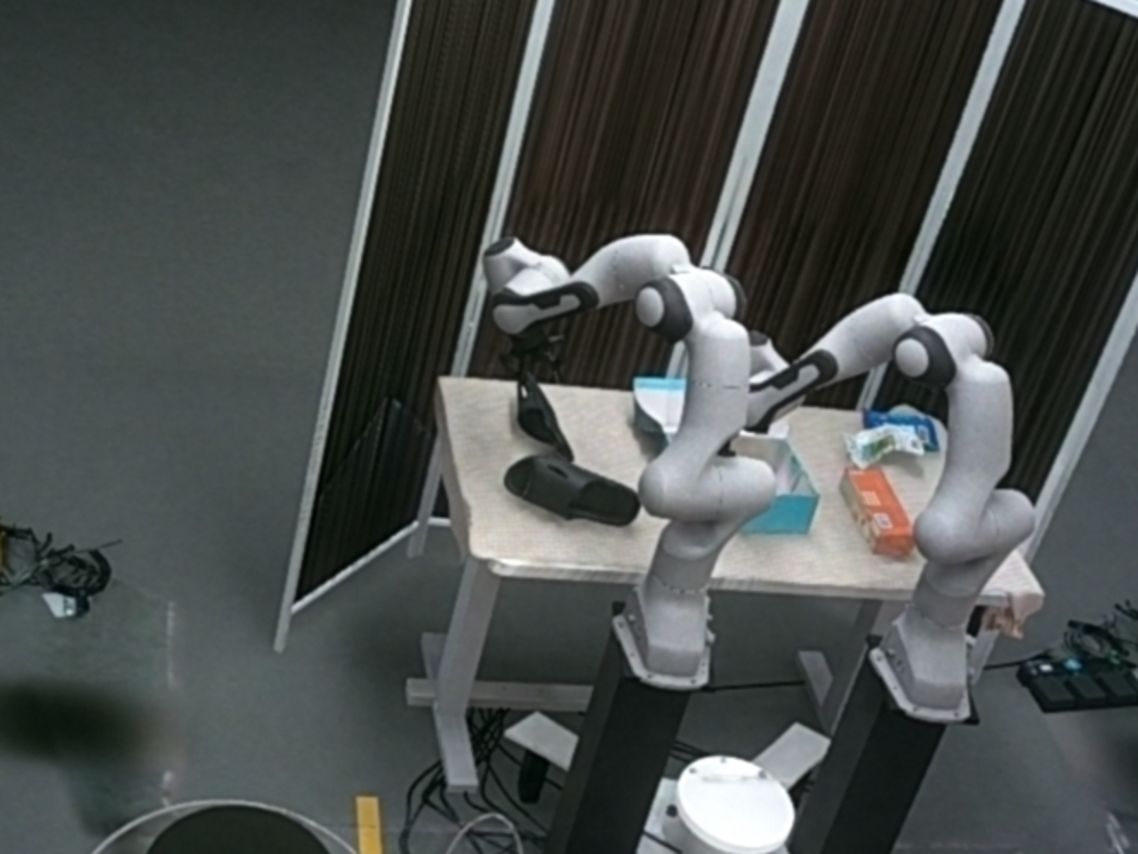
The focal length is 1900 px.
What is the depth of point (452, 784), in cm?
403.0
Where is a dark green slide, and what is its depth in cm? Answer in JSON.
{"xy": [566, 483], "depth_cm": 369.2}
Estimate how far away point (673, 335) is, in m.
3.287
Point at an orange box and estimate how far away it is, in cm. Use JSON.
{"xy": [882, 523], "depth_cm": 386.3}
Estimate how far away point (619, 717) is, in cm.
351.9
